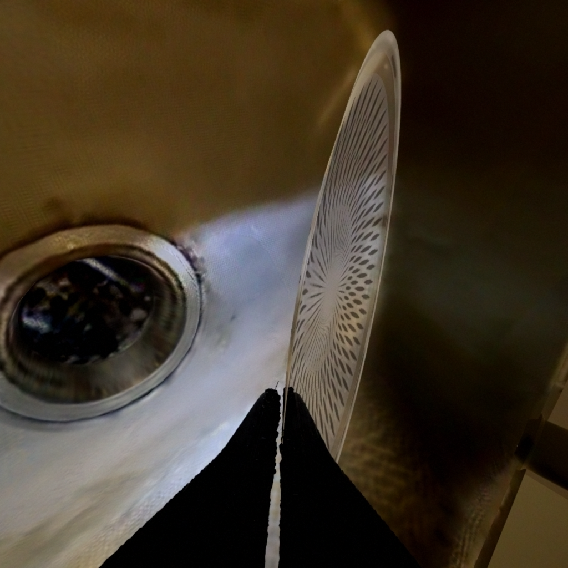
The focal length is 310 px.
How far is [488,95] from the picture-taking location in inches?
8.44

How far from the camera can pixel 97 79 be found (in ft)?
0.433

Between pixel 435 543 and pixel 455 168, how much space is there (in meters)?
0.281

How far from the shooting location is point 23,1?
0.110 metres

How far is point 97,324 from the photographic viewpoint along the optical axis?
19.3 cm

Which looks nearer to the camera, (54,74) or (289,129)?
(54,74)

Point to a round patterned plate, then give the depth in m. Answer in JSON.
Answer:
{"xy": [307, 377], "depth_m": 0.170}

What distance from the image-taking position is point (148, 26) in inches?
5.40

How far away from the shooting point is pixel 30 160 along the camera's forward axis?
0.127 meters

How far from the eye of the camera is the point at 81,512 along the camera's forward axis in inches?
7.51

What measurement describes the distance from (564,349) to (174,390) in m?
0.299

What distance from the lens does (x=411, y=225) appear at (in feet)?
0.959

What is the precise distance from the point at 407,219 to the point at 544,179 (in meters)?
0.102

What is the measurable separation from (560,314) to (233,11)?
0.975 ft

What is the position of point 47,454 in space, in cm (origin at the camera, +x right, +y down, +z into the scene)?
(-12.8, 9.3, 16.9)

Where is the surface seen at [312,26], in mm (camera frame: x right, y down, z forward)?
(17, -159, 193)

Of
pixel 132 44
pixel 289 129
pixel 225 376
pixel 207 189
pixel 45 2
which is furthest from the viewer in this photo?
pixel 225 376

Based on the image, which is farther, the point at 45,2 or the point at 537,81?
the point at 537,81
